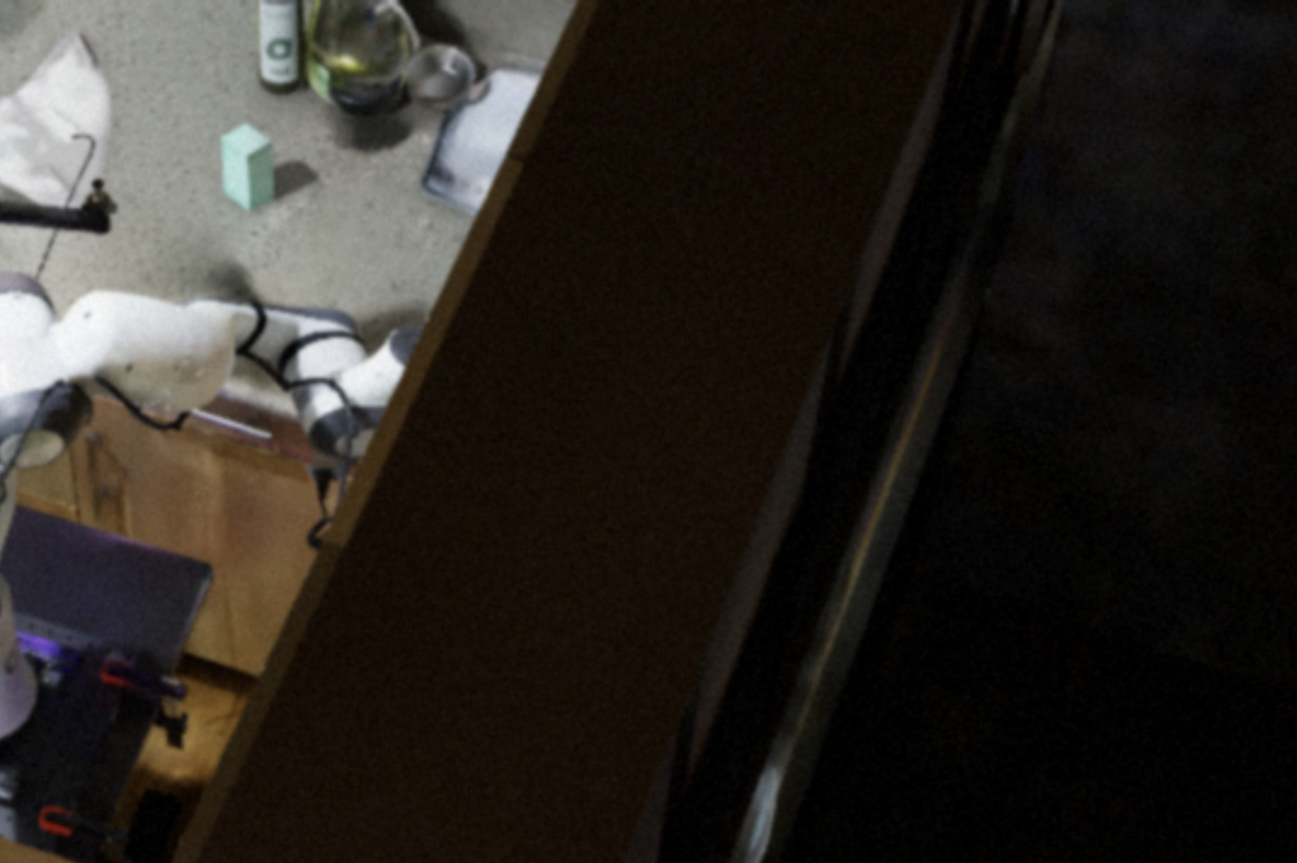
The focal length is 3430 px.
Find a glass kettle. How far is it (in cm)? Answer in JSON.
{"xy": [364, 73], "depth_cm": 450.2}
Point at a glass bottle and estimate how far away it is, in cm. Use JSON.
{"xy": [289, 69], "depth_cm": 452.4}
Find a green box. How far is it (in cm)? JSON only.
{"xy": [255, 185], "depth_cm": 442.6}
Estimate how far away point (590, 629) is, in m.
2.542
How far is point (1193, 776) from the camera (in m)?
5.068
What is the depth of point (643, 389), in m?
2.661
